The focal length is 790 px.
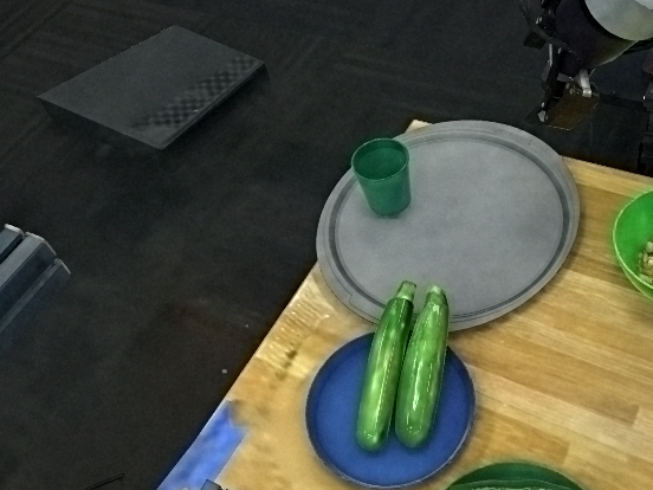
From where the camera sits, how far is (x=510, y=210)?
1010 mm

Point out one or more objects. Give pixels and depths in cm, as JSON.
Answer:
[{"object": "green cup", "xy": [377, 158], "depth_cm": 104.8}, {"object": "long green vegetable", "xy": [414, 372], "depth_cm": 84.3}]

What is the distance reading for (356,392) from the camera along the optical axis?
0.902 metres

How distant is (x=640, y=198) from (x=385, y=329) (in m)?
0.330

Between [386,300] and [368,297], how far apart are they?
0.022m

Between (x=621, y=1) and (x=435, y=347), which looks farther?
(x=435, y=347)

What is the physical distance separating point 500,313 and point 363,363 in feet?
0.548

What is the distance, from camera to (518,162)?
1.056 meters

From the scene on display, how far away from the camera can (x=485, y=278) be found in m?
0.955

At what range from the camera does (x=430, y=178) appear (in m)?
1.075

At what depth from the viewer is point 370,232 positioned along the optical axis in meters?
1.040

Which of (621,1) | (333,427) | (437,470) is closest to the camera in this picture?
(621,1)

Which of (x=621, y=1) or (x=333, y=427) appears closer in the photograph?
(x=621, y=1)

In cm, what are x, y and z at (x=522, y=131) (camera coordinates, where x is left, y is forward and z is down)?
(-27.2, 107.9, -15.6)

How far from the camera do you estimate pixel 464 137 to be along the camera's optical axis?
110.6 cm

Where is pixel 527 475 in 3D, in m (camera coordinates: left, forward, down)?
(-0.199, 0.797, 0.225)

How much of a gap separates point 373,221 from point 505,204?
0.174m

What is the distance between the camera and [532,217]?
0.995 metres
